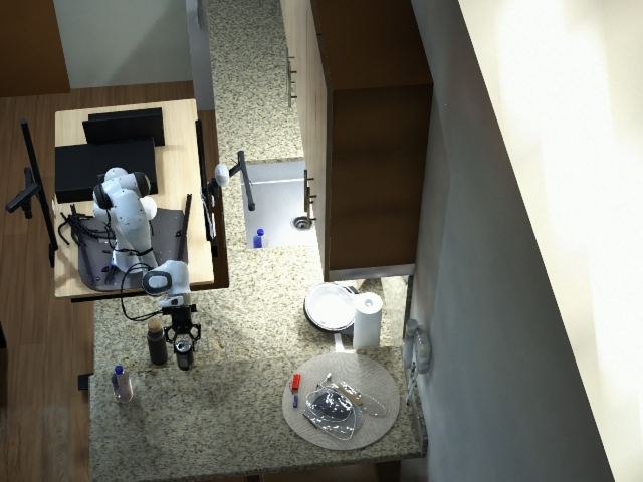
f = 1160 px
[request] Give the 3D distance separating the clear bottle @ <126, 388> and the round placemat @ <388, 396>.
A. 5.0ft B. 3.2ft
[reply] B
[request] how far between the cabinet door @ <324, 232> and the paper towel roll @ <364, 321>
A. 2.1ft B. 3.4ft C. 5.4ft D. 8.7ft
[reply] A
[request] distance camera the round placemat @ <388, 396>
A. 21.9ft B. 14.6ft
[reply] B
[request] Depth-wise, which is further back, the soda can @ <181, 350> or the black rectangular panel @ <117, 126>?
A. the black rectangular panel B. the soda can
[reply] A
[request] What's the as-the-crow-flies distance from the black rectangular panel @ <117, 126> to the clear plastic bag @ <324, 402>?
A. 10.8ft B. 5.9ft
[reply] B
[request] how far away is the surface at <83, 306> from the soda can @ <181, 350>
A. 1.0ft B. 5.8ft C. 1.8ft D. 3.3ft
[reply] B
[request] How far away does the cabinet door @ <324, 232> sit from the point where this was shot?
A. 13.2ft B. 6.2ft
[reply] A
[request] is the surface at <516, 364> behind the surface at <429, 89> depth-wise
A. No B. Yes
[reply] A
